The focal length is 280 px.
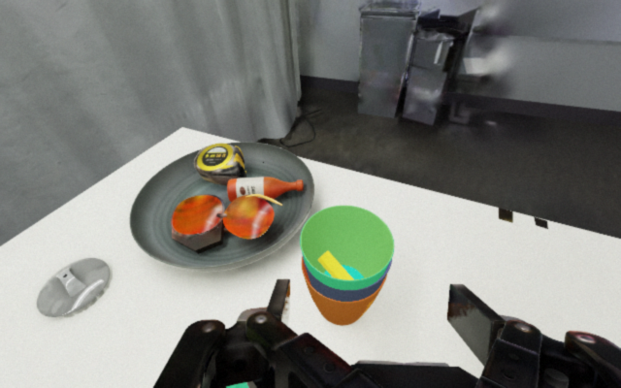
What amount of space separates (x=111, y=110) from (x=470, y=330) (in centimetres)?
110.0

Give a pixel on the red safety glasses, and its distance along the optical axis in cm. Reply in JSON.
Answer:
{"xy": [254, 218], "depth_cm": 35.6}

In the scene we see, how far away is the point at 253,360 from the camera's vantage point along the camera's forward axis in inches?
4.09

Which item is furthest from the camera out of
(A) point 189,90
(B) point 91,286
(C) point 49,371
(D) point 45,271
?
(A) point 189,90

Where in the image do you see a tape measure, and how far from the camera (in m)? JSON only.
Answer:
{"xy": [219, 167], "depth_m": 0.423}

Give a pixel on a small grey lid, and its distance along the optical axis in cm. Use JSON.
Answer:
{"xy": [88, 281], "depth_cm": 33.1}

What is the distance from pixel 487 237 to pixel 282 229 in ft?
0.883

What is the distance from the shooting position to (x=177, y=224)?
0.372 meters

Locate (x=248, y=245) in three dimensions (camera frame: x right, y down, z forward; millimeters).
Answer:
(-79, 67, 363)

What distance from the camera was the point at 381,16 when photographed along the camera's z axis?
172.9 centimetres

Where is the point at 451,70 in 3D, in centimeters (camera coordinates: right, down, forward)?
(87.0, -76.2, 174.4)

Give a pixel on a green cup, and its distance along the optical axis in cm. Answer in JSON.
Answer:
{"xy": [350, 226], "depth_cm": 27.5}

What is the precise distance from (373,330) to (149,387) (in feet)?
0.712

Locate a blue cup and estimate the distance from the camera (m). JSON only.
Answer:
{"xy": [366, 293], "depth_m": 0.229}

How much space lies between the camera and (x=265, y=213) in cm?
35.9

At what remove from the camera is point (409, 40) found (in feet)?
5.777

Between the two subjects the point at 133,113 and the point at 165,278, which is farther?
the point at 133,113

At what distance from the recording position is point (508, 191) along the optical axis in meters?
1.522

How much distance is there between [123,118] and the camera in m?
0.946

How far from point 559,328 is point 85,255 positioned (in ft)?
1.820

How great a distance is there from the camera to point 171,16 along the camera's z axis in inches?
39.07

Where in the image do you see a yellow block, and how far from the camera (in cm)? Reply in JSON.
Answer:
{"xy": [331, 265], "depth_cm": 27.4}

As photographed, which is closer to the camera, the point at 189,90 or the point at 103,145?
the point at 103,145
